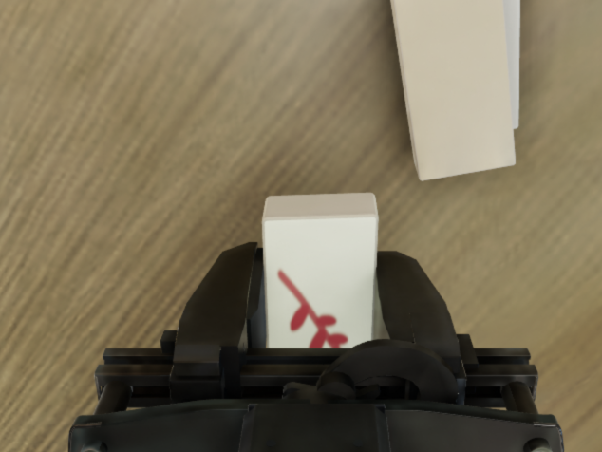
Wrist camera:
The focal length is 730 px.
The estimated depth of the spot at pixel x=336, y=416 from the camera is one hundred forty-one millimetres.
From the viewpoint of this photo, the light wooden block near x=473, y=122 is two hundred ten millimetres away.
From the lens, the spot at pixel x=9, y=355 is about two hundred eighty-nine millimetres away.
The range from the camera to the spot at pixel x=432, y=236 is two hundred sixty millimetres.
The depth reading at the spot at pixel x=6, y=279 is two hundred seventy-four millimetres.
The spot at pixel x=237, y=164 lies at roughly two hundred fifty millimetres from the camera.
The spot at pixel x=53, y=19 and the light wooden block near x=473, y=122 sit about one hundred thirty-four millimetres from each other.
